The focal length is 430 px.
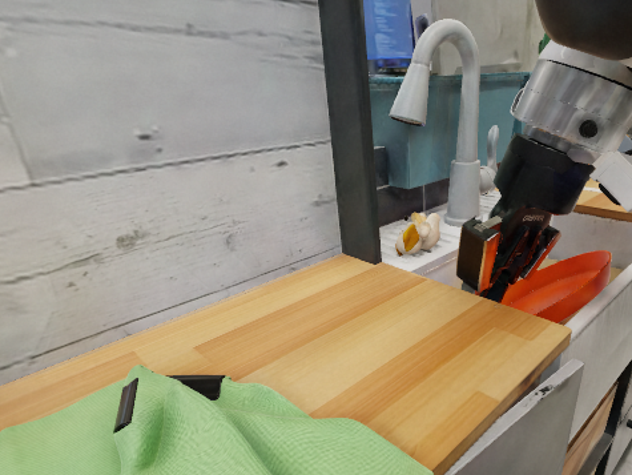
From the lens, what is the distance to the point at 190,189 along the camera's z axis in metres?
0.365

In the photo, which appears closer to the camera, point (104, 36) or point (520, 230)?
point (104, 36)

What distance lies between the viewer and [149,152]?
13.51 inches

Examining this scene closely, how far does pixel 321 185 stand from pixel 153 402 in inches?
10.46

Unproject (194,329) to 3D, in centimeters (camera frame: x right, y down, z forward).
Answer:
(-9.1, 7.4, 35.1)

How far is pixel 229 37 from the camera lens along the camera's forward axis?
0.364m

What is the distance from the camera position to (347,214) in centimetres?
44.8

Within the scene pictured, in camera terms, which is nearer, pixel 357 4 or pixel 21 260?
pixel 21 260

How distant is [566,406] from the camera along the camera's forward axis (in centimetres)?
26.9

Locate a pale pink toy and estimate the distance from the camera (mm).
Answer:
(427, 236), 437 mm

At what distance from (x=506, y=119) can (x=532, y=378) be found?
46.0 centimetres

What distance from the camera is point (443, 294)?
1.176ft

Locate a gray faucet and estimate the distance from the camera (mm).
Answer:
[407,100], 436 mm

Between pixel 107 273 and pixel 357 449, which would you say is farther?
pixel 107 273

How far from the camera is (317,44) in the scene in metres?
0.411

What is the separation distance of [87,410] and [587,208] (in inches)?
23.79

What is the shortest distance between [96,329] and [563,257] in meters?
0.590

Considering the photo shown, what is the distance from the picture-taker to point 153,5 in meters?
0.331

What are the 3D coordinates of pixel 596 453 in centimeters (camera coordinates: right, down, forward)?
(43.3, 33.2, 56.6)
